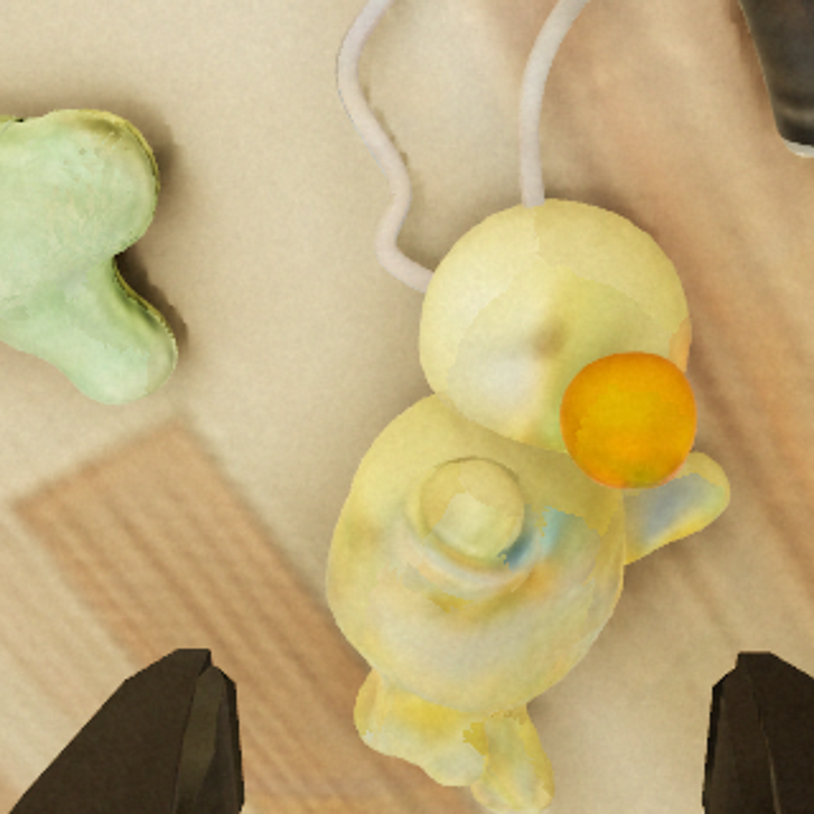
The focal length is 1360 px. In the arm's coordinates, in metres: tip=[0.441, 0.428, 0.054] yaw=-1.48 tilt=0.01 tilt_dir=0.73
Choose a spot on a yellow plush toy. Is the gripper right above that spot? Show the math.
Yellow plush toy: at (448, 593)
Where the gripper would land: (471, 639)
Error right in the picture ≈ -0.002 m
Error up in the picture ≈ 0.008 m
Picture right, in the arm's axes = (cos(yaw), sin(yaw)) = (cos(-1.48), sin(-1.48)) = (0.091, -0.996)
Picture up, in the arm's axes = (-sin(yaw), cos(yaw)) = (0.996, 0.091)
Move = error right · picture right + error up · picture up = -0.002 · (0.091, -0.996) + 0.008 · (0.996, 0.091) = (0.008, 0.003) m
Goal = tip + move = (0.441, 0.428) + (0.008, 0.003) = (0.449, 0.431) m
Distance to move = √(0.008² + 0.003²) = 0.009 m
Lined up (within 0.02 m)? 0.009 < 0.02, so yes
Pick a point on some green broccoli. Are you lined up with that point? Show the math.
Green broccoli: at (26, 281)
Where the gripper would land: (471, 639)
Error right in the picture ≈ -0.048 m
Error up in the picture ≈ 0.040 m
Picture right, in the arm's axes = (cos(yaw), sin(yaw)) = (cos(-1.48), sin(-1.48)) = (0.091, -0.996)
Picture up, in the arm's axes = (-sin(yaw), cos(yaw)) = (0.996, 0.091)
Move = error right · picture right + error up · picture up = -0.048 · (0.091, -0.996) + 0.040 · (0.996, 0.091) = (0.035, 0.051) m
Goal = tip + move = (0.441, 0.428) + (0.035, 0.051) = (0.476, 0.479) m
Distance to move = √(0.035² + 0.051²) = 0.062 m
Lined up (within 0.02 m)? 0.062 ≥ 0.02, so no
